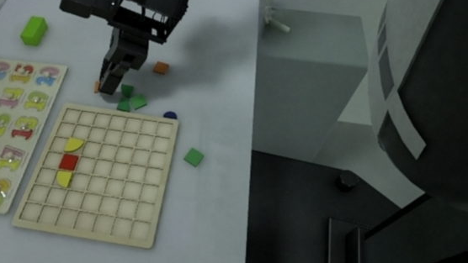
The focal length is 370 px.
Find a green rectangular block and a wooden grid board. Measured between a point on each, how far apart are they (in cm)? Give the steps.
Green rectangular block: at (39, 28), depth ~ 80.3 cm
Wooden grid board: at (114, 162), depth ~ 63.7 cm
Difference in the image plane ~ 32.7 cm
Depth difference = 80.3 - 63.7 = 16.6 cm
Straight-line distance = sqrt(difference in the image plane**2 + depth difference**2) = sqrt(32.7**2 + 16.6**2) = 36.7 cm
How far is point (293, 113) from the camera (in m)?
1.055
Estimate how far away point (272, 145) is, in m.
1.228
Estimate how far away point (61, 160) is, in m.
0.635
